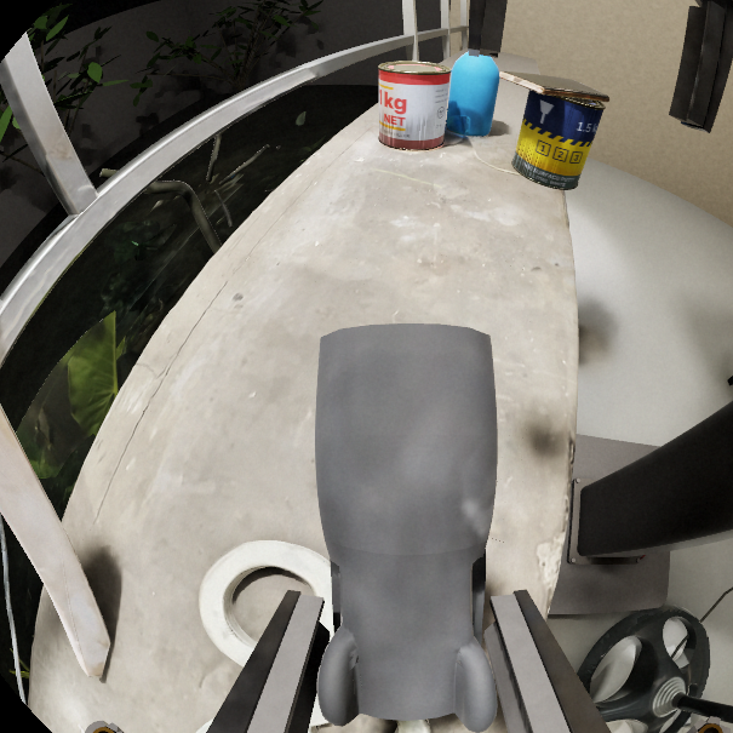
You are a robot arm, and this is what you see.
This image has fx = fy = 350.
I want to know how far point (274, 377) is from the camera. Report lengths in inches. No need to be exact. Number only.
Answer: 11
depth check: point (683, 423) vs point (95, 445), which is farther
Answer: point (683, 423)
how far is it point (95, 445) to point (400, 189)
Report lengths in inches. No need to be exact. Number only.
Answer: 17
